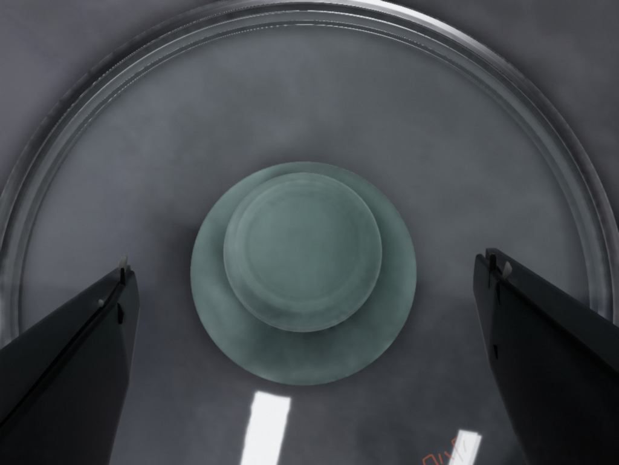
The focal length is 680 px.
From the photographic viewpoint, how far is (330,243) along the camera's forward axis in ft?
0.411

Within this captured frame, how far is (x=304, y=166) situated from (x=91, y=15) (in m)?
0.085

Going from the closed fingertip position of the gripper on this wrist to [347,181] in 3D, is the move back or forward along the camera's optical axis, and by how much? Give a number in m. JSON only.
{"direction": "forward", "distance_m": 0.025}

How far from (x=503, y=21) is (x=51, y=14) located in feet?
0.423

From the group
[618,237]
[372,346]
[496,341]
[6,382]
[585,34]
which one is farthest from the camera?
[585,34]

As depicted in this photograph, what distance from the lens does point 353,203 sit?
0.416 feet

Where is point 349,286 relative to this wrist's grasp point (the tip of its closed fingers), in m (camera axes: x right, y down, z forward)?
(0.008, -0.001, -0.006)

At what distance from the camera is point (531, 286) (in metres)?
0.110

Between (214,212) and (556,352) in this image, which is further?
(214,212)

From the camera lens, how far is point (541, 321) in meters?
0.098

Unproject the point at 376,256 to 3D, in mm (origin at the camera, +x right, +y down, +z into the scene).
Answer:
(12, 4, 126)

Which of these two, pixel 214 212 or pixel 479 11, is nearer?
pixel 214 212

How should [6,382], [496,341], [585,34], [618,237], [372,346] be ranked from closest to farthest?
[6,382] < [496,341] < [372,346] < [618,237] < [585,34]

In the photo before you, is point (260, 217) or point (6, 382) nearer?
point (6, 382)

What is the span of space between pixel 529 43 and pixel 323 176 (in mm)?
95

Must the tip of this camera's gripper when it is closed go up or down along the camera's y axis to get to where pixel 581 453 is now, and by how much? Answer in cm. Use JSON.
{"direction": "down", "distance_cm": 1.9}

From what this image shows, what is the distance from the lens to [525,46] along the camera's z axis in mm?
191

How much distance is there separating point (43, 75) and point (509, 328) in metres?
0.146

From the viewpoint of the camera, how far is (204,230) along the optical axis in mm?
152

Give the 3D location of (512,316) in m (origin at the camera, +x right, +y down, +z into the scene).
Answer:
(0.032, 0.013, 0.107)

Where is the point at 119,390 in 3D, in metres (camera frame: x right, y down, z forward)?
(-0.032, 0.027, 0.114)

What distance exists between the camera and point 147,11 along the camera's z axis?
0.193 m

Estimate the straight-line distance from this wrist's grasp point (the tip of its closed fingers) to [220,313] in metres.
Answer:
0.027

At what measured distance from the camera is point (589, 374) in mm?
87

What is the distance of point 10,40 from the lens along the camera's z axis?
0.627 feet

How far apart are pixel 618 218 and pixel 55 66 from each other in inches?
6.27

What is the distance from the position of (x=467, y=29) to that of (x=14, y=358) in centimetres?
15.1
